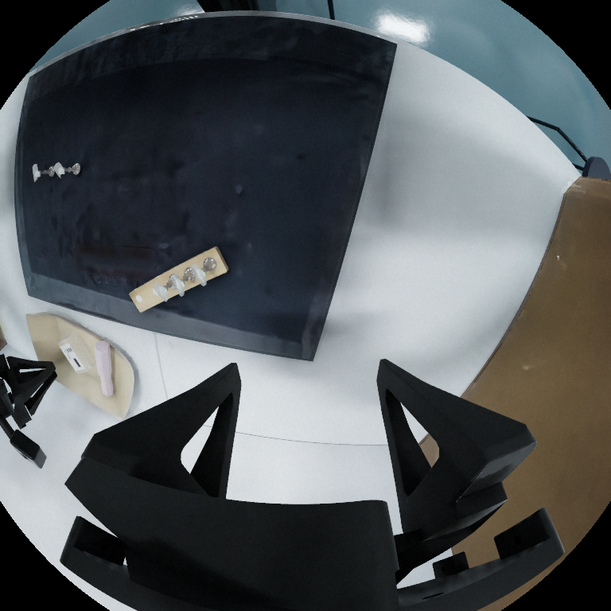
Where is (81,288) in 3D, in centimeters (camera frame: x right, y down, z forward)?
(-27.0, -2.1, 21.5)

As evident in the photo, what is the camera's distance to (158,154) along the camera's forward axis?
0.161m

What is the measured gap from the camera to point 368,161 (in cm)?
17.1

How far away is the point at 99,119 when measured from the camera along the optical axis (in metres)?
0.133

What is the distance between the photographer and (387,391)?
102 mm

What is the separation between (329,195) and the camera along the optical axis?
18.5 centimetres

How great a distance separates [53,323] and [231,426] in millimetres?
360

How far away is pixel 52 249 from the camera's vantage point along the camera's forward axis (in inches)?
7.43

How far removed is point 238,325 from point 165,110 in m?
0.215

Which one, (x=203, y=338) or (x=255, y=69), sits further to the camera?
(x=203, y=338)

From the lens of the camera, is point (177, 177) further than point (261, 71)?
Yes

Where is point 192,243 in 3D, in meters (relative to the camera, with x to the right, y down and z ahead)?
(-0.099, -0.055, 0.200)

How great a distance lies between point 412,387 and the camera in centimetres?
7.6

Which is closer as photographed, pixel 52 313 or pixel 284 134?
pixel 284 134

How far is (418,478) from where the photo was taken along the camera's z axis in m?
0.075

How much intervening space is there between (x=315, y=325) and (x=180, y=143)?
20.8 centimetres

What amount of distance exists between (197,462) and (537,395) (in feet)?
1.059

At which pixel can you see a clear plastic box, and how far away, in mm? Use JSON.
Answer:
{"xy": [69, 348], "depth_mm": 228}
